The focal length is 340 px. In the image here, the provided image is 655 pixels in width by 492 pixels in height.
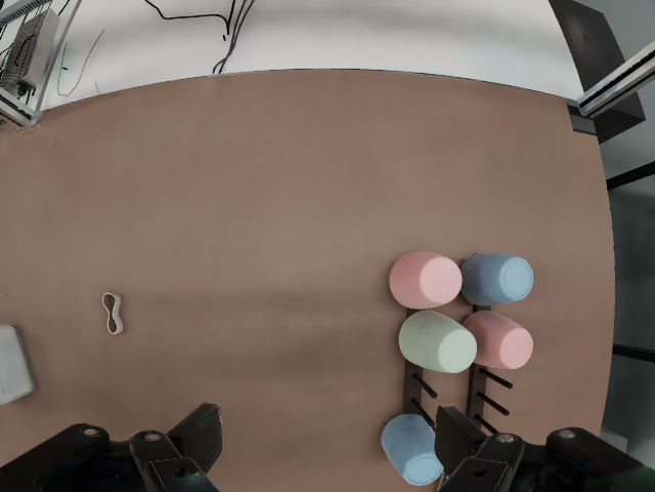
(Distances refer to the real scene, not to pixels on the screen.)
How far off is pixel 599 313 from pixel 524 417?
245mm

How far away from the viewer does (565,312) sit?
19.09 inches

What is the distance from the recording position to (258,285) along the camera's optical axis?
18.96 inches

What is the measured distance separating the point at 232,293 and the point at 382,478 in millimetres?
384

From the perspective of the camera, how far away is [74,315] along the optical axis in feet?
1.539

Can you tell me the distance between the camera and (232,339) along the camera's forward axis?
47.3 centimetres

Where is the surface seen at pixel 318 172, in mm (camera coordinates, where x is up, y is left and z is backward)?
(110, 13, -499)

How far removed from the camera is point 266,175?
0.498m

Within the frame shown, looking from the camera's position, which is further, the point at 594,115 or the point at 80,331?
the point at 594,115

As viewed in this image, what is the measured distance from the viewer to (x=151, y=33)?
0.538 m

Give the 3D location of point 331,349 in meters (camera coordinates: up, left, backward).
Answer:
(-0.150, -0.005, -0.474)

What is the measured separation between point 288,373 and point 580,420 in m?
0.575

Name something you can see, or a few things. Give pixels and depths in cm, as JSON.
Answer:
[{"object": "white figure eight band", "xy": [115, 313], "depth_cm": 46.2}, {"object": "light green cup", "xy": [426, 350], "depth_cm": 37.9}, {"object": "pink cup", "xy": [438, 283], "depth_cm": 36.5}, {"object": "blue cup", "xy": [492, 282], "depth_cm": 38.0}, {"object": "black cup rack", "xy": [478, 406], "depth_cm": 45.1}]

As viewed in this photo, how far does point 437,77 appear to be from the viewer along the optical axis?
20.52 inches

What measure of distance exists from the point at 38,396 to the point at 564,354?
101.1cm

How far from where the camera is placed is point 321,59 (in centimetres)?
53.3
